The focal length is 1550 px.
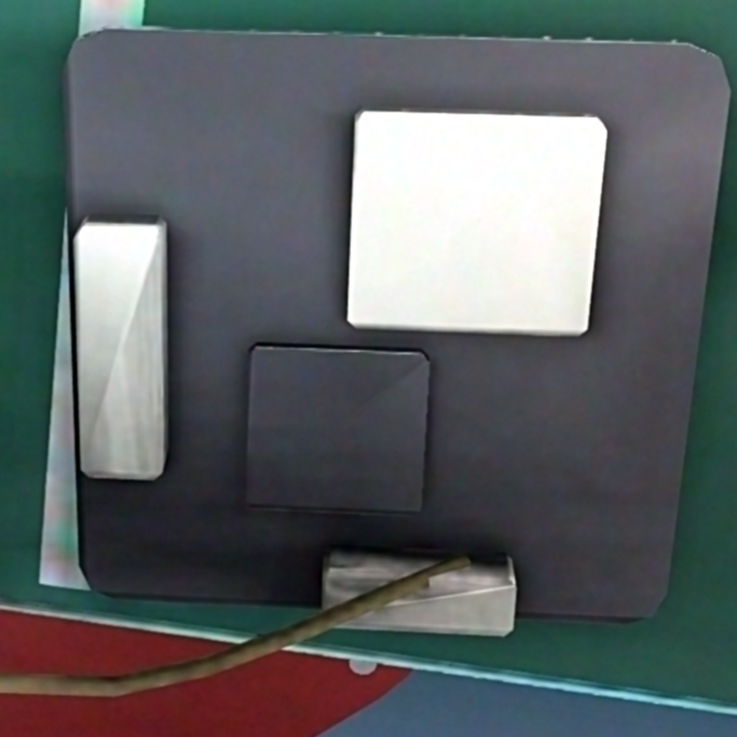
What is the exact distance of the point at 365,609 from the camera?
0.096m

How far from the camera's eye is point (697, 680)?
0.137m

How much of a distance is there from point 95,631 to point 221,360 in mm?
622

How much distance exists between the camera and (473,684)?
43.11 inches

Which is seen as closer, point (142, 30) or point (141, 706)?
point (142, 30)

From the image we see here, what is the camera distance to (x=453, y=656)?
13.7 cm

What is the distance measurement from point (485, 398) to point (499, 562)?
11 millimetres

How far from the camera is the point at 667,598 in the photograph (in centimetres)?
13.4

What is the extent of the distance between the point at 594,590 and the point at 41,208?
0.051m

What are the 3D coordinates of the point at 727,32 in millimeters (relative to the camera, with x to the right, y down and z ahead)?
(26, -24, 114)

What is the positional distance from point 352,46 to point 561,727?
1065mm

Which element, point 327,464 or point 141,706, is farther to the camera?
point 141,706

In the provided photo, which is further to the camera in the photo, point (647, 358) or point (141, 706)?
point (141, 706)

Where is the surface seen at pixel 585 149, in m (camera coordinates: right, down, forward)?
(0.012, -0.012, 0.087)

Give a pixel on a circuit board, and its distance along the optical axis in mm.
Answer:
(271, 271), 93 mm

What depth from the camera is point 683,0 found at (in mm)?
113

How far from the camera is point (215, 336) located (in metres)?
0.094

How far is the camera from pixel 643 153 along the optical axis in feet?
0.294
